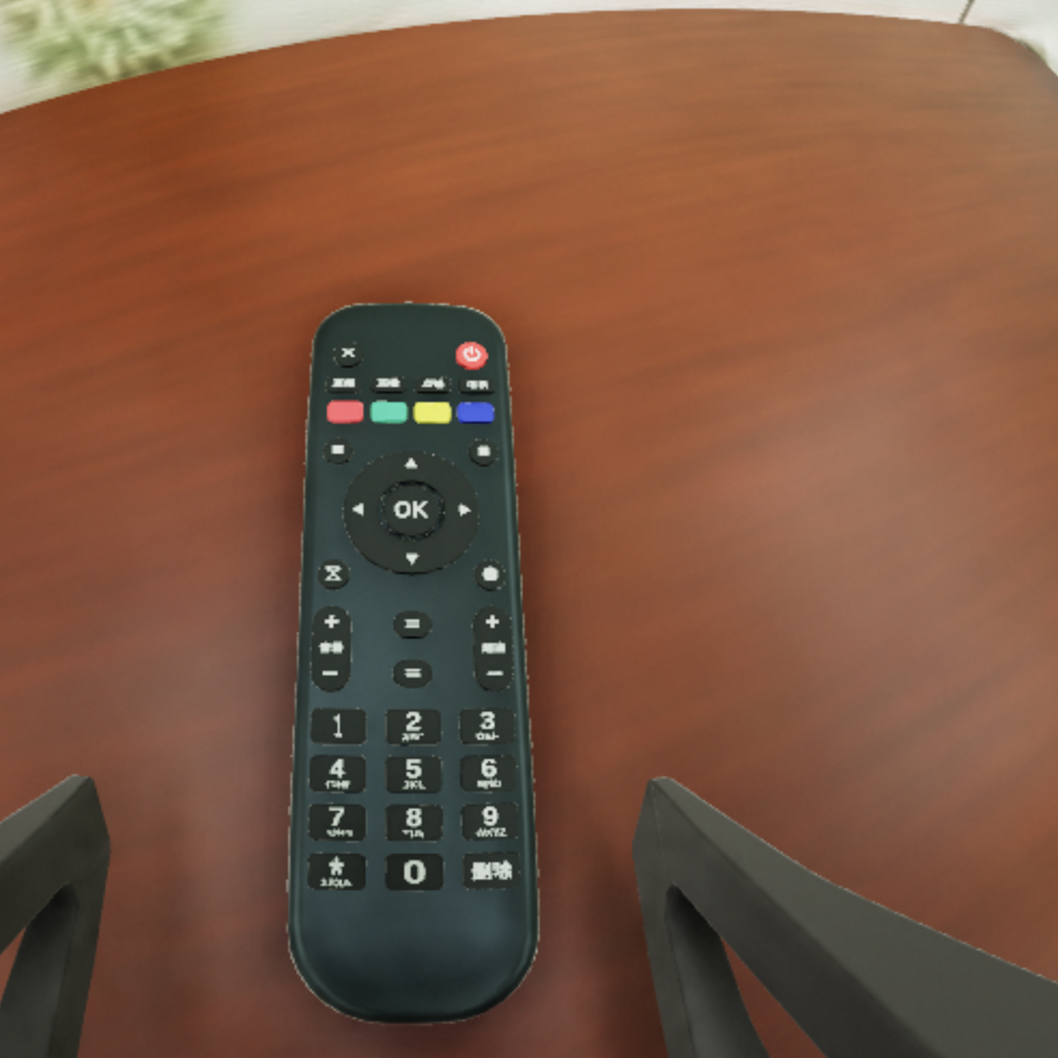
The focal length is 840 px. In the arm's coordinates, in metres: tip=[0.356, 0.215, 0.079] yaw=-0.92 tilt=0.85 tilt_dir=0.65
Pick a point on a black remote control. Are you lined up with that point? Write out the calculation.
Black remote control: at (383, 420)
Spot straight below the gripper: (373, 834)
Offset right in the image ≈ 0.002 m
Offset up in the image ≈ 0.080 m
Image right, in the arm's axes = (cos(yaw), sin(yaw)) = (cos(-0.92), sin(-0.92)) = (0.606, -0.796)
Image up, in the arm's axes = (-sin(yaw), cos(yaw)) = (0.796, 0.606)
Move = offset right × image right + offset up × image up = 0.002 × (0.606, -0.796) + 0.080 × (0.796, 0.606) = (0.065, 0.047) m
Target = tip + move = (0.356, 0.215) + (0.065, 0.047) = (0.421, 0.262) m
Length of the move = √(0.065² + 0.047²) = 0.080 m
Lined up (within 0.02 m)? 0.080 ≥ 0.02, so no
